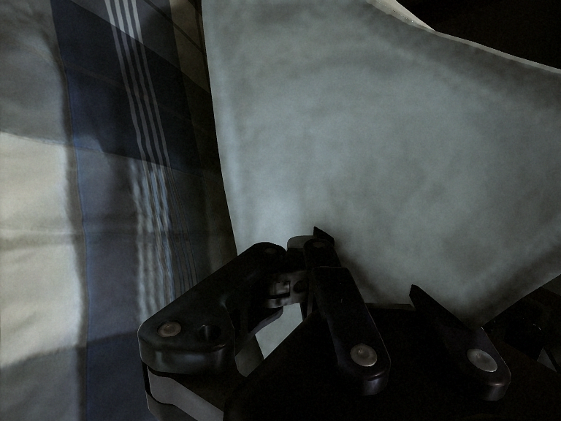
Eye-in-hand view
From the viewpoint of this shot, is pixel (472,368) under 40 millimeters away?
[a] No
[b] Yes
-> a
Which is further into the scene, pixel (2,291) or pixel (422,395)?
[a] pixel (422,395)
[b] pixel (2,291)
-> b
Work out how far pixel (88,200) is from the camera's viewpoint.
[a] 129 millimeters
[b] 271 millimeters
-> b
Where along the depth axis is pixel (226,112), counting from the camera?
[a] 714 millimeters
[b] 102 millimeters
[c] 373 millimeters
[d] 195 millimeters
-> d
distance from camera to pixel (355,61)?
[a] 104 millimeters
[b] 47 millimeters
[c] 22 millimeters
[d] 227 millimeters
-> a
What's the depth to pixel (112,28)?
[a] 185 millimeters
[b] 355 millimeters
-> b
